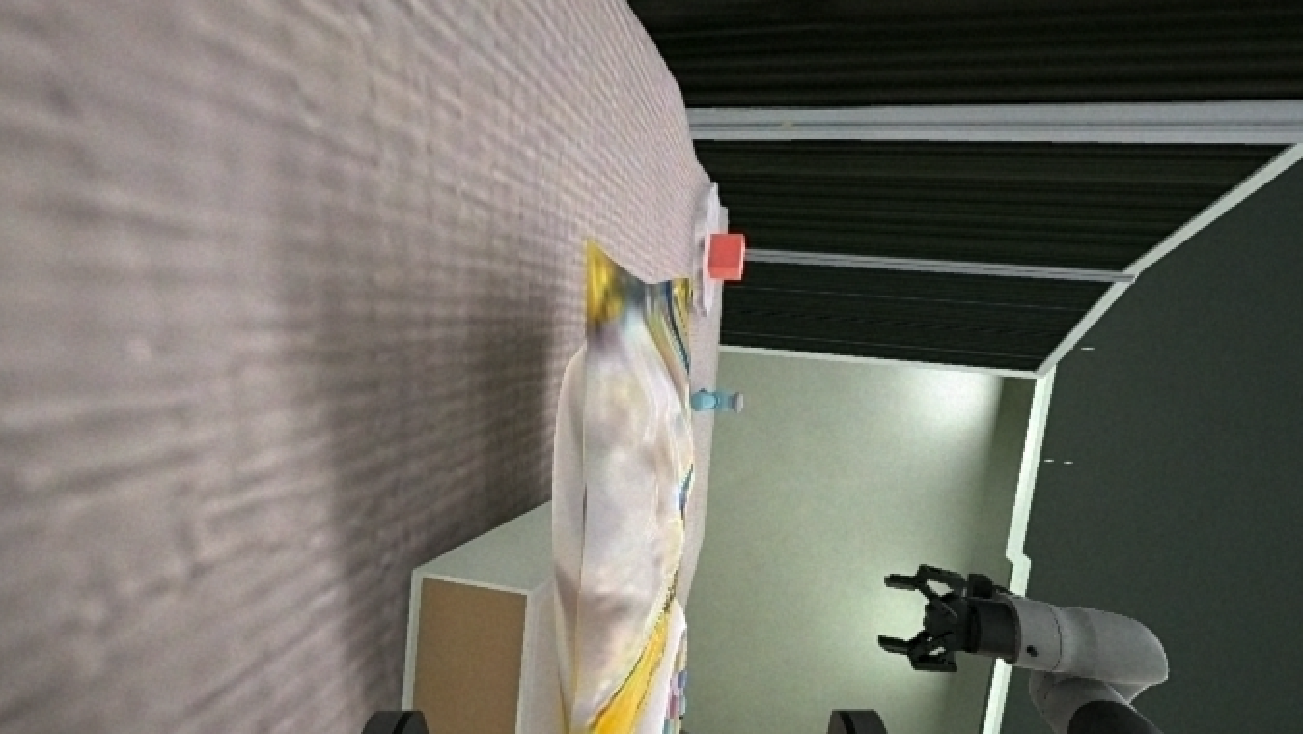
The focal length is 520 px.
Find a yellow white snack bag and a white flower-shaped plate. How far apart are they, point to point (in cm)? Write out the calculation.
Yellow white snack bag: at (641, 323), depth ≈ 15.3 cm
White flower-shaped plate: at (705, 213), depth ≈ 65.3 cm
Gap across the image ≈ 21.9 cm
Depth gap = 65.3 - 15.3 = 50.0 cm
Straight-line distance = √(gap across the image² + depth gap²) = √(21.9² + 50.0²) = 54.6 cm
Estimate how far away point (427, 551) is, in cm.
16.9
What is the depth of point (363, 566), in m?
0.141
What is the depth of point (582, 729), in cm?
15.6
